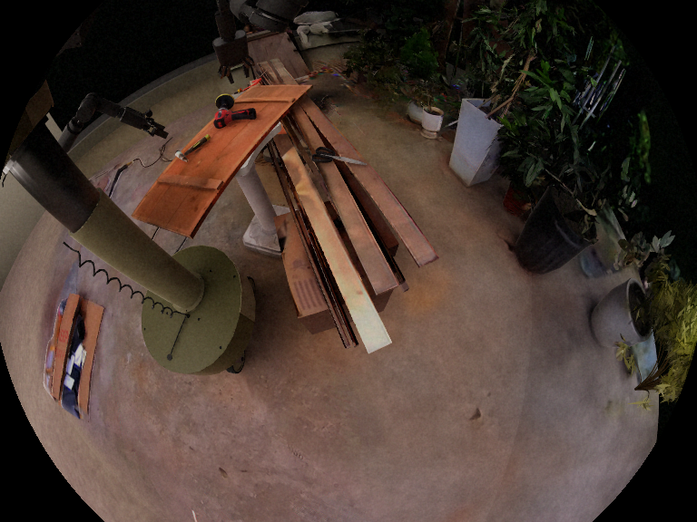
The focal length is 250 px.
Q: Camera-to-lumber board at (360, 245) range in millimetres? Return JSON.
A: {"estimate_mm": 604}
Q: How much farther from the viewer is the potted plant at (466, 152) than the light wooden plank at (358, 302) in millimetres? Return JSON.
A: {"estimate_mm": 802}
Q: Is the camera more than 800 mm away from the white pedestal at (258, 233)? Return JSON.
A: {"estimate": true}
